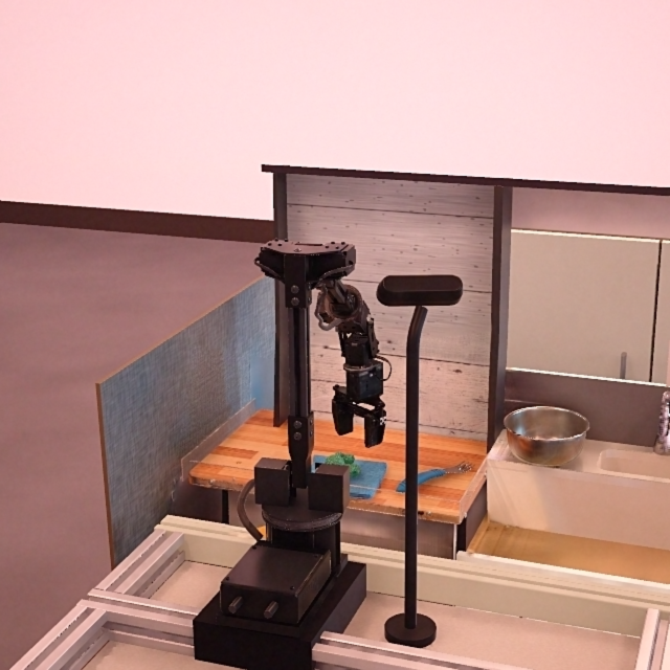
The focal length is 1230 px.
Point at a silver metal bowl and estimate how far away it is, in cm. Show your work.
Position in the image: (554, 444)
Edge pixels: (506, 436), (585, 436)
Span in the image = 585 - 506 = 79 px
Real span: about 10.8 cm
Depth = focal length * real span / span in the image = 1230 * 10.8 / 79 = 168.2 cm
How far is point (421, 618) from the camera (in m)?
1.431
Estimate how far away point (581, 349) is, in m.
2.324
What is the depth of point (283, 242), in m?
1.404
